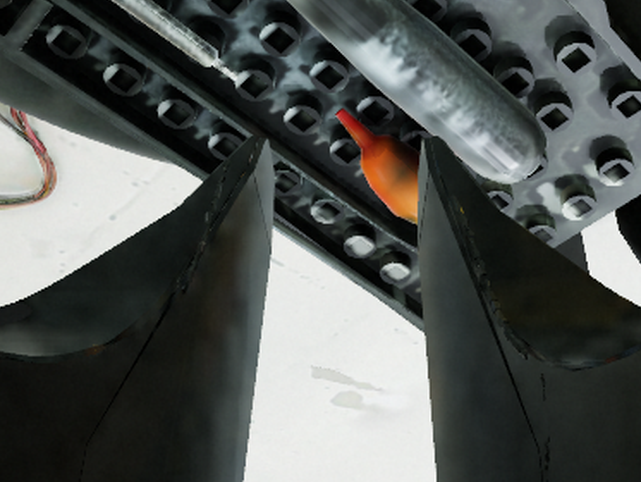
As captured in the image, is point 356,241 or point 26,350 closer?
point 26,350

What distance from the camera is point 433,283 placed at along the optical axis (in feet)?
0.41

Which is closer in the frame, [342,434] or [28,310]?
[28,310]

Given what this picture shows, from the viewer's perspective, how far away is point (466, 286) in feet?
0.30

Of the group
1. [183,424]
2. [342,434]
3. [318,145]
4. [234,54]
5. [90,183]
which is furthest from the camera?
[342,434]

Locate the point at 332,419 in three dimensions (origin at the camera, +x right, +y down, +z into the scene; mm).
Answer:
(17, 247, 1262)

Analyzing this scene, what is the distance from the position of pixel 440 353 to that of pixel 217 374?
0.097ft

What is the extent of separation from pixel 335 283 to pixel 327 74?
30.81 inches

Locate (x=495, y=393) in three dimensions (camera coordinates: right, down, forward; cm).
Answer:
(1.5, 1.3, 7.7)

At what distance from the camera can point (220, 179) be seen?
12.0cm

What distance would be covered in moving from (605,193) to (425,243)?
0.20 m

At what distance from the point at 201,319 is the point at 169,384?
1.4 cm

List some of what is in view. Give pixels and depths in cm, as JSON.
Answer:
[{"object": "grey screwdriver", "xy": [495, 129], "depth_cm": 26.1}]

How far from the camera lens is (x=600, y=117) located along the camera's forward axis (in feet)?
0.96

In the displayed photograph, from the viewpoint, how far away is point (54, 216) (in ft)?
3.30

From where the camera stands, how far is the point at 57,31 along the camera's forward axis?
0.27 metres

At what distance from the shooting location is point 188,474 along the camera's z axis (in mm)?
95

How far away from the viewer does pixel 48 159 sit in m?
0.93
